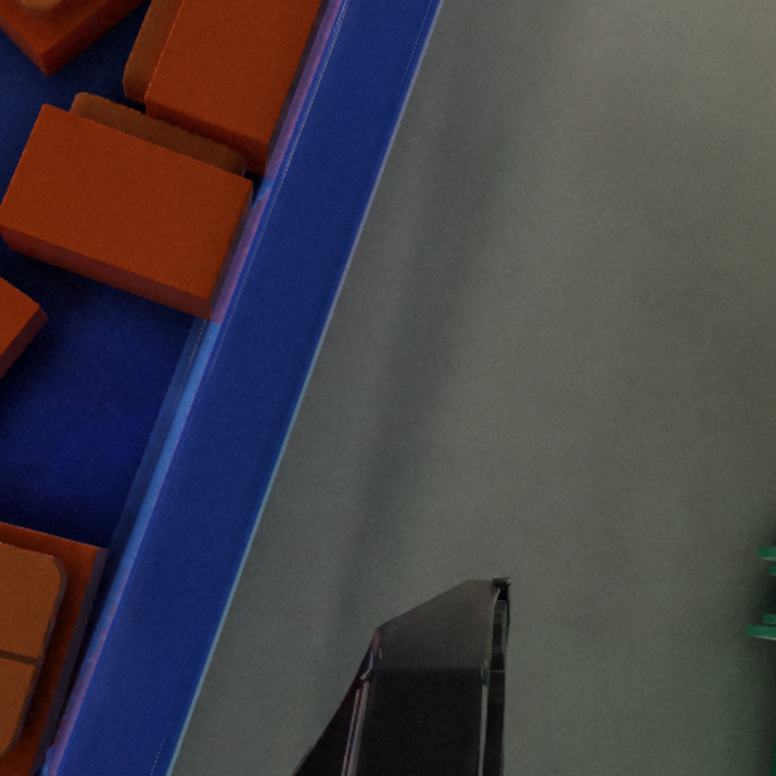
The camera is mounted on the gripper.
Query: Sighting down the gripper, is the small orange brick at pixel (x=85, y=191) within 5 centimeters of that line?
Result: Nope
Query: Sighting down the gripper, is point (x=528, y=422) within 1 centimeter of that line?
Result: Nope
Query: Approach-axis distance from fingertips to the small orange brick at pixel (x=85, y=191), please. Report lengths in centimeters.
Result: 8.4 centimeters
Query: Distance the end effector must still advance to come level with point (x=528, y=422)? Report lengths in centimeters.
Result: 9.9 centimeters
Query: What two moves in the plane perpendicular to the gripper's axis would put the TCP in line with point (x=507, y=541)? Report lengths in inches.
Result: Left: 0.4 inches, down: 1.9 inches
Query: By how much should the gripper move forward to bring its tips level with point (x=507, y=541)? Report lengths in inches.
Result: 3.4 inches
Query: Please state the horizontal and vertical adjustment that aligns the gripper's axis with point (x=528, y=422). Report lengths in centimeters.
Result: Left: 0.8 centimeters, down: 3.2 centimeters
